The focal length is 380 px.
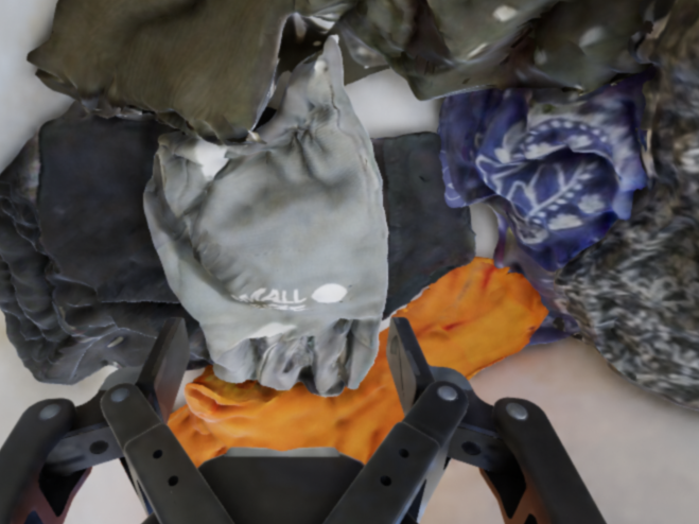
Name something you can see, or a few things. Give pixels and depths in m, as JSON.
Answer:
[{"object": "light grey cloth", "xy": [301, 296], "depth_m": 0.157}, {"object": "blue patterned cloth", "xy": [576, 172], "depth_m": 0.157}]

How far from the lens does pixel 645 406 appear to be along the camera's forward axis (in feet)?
0.657

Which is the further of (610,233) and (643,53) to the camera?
(610,233)

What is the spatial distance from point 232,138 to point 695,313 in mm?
174

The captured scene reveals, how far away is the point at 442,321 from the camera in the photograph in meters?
0.247

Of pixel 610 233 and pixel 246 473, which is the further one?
pixel 610 233

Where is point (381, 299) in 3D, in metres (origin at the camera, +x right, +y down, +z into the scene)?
(0.012, 0.018, 0.183)

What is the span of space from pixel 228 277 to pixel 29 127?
0.097 meters

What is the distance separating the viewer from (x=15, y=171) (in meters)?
0.131

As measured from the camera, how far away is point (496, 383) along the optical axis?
9.96 inches

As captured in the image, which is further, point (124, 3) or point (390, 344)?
point (390, 344)

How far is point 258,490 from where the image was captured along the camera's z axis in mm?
90

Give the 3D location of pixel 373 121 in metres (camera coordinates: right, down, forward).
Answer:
(0.009, -0.067, 0.184)

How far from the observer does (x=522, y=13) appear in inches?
4.60

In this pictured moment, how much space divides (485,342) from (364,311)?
10.8 centimetres

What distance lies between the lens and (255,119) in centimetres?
11.5

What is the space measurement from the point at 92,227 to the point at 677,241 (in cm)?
22.3

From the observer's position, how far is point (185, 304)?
0.157 m
